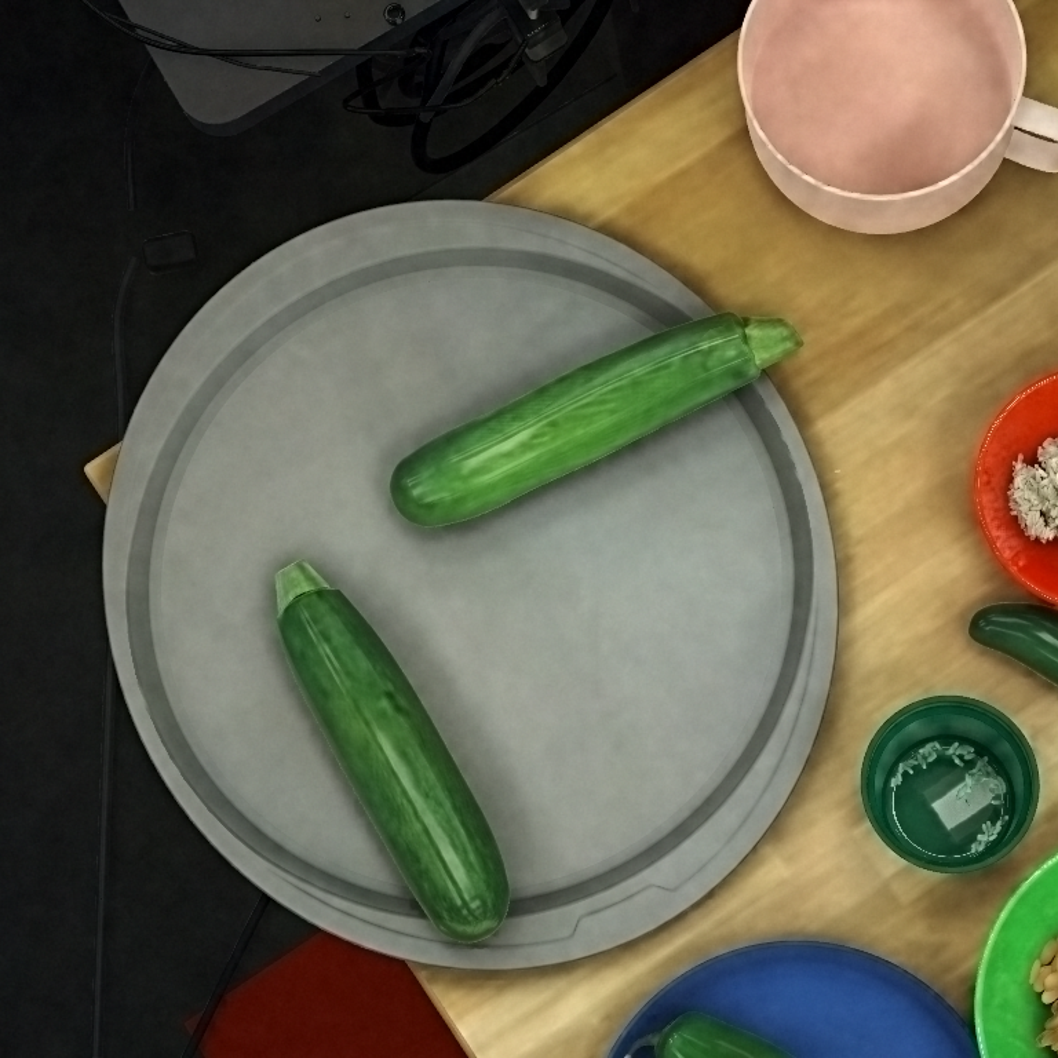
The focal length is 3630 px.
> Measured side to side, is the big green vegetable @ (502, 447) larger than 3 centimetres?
Yes.
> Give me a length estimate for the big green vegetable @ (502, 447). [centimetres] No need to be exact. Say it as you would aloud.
Nineteen centimetres.
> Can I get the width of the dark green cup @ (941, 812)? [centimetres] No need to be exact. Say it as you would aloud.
Eight centimetres.
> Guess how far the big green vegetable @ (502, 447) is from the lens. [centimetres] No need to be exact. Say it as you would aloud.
One hundred sixty-one centimetres.
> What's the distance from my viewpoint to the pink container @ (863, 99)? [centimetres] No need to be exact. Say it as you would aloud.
One hundred sixty-seven centimetres.
